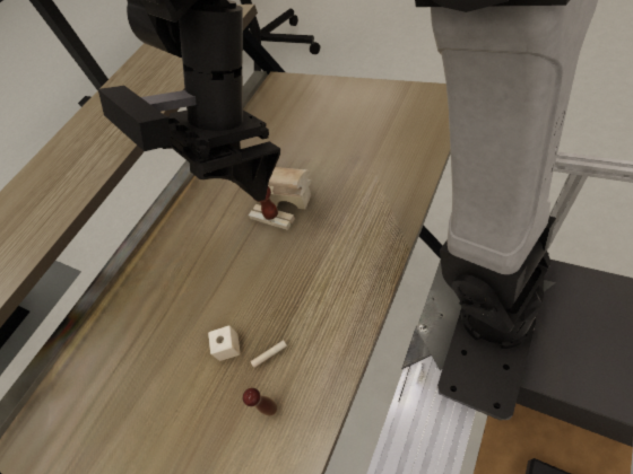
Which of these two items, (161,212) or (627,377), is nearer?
(627,377)

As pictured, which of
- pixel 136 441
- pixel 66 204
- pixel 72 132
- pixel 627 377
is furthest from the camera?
pixel 72 132

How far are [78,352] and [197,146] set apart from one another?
37.1 centimetres

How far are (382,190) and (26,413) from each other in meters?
0.582

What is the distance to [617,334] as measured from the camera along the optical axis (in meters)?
0.409

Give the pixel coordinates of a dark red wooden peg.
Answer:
(269,406)

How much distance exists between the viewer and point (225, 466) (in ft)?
1.339

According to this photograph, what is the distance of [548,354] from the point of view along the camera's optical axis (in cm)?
41.0

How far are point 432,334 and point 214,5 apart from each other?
0.391 m

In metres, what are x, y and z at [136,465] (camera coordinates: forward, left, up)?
(0.426, 0.209, -0.265)

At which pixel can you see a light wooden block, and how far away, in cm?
(226,347), 45.8 cm

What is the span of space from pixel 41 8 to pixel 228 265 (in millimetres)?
1989

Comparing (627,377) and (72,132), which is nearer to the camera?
(627,377)

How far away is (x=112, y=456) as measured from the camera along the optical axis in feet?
1.432

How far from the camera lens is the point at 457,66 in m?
0.205

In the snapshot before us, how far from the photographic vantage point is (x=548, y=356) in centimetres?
40.9

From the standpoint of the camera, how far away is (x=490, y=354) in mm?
405

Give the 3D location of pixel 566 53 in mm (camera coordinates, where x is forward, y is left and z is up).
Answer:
(187, -112, 82)

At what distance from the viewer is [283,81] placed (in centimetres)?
79.4
